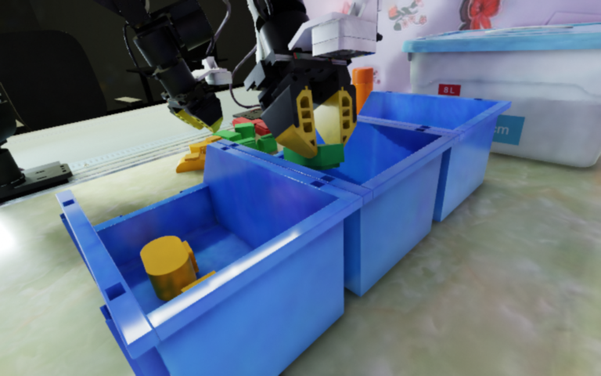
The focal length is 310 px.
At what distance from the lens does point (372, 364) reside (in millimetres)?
219

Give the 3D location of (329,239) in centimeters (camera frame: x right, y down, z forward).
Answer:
(2.0, 3.5, 21.1)

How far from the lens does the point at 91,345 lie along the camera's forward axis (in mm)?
254

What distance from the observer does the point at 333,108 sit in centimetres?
31.8

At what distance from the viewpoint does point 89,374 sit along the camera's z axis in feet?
0.759

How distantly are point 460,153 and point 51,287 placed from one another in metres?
0.461

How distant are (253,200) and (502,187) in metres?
0.342

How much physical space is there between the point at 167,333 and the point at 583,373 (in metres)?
0.260

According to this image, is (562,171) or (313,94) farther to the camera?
(562,171)

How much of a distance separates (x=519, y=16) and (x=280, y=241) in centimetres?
77.4

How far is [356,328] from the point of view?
0.245 m

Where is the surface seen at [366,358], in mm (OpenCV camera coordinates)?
(48, 124, 223)

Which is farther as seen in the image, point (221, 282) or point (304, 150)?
point (304, 150)

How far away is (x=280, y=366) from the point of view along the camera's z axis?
216 millimetres

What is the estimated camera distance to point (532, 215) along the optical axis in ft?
1.167

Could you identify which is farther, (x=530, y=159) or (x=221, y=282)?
(x=530, y=159)

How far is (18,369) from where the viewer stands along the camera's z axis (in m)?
0.240

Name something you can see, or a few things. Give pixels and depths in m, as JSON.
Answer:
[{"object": "blue container", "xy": [390, 197], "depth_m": 0.255}, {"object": "orange rounded toy brick", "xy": [172, 273], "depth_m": 0.274}]
